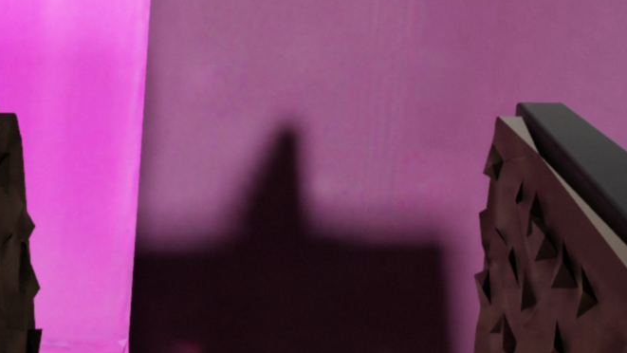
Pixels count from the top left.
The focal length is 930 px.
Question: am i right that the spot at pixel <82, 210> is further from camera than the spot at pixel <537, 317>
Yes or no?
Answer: Yes.

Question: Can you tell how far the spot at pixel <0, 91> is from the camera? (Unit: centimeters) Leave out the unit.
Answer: 16.0

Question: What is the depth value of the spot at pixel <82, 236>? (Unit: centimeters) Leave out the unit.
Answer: 16.4

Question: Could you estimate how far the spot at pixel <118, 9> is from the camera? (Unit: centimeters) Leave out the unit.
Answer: 17.0

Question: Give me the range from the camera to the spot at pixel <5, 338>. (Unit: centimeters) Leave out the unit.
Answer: 7.2

